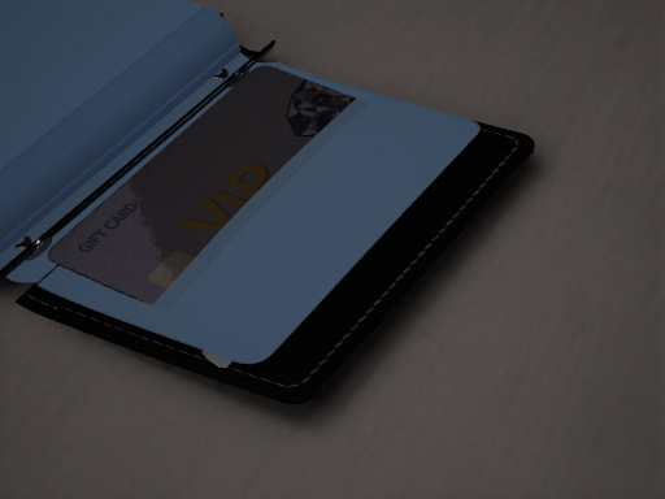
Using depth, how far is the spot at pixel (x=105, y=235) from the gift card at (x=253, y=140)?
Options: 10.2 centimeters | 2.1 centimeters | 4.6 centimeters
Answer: 4.6 centimeters
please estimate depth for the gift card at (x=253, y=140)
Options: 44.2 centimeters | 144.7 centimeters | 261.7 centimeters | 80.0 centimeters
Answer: 44.2 centimeters
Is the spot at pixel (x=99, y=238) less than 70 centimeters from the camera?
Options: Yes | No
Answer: Yes
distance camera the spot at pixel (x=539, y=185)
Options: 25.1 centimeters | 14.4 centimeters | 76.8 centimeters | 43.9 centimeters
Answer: 43.9 centimeters
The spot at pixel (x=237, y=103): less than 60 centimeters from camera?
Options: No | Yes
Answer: Yes
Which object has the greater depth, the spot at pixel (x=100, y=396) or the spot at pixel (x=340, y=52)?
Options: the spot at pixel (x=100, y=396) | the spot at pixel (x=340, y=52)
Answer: the spot at pixel (x=340, y=52)
